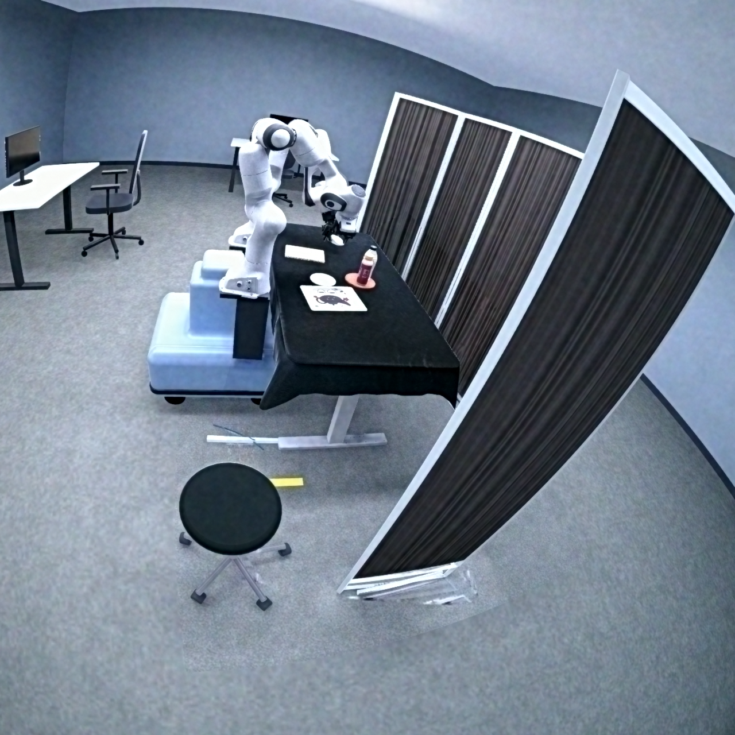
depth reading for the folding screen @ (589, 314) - 0.61 meters.
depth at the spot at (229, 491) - 1.06 meters.
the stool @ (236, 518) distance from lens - 1.00 meters.
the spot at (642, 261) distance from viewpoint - 0.55 meters.
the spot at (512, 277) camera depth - 1.95 meters.
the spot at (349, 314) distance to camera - 1.62 meters.
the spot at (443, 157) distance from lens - 2.29 meters.
